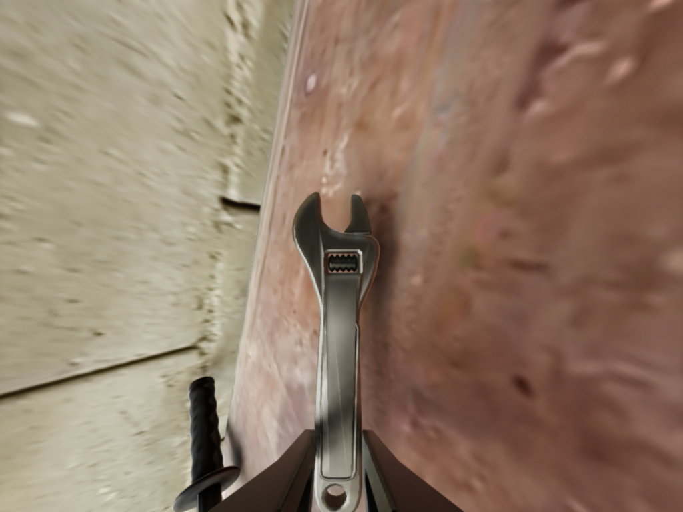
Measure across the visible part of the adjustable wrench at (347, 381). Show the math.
True span ≈ 13.0 cm
Edge pixels: (334, 230), (358, 505)
Apparent span = √((358 - 334)² + (505 - 230)²) = 276 px
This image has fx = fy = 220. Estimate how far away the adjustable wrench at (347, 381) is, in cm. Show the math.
Distance = focal length · true span / apparent span = 220 · 13.0 / 276 = 10.4 cm
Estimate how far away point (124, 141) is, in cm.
20.0
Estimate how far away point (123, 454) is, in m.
0.29
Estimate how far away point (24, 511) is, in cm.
24.1
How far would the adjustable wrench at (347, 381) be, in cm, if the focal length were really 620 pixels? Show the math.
Distance = focal length · true span / apparent span = 620 · 13.0 / 276 = 29.2 cm
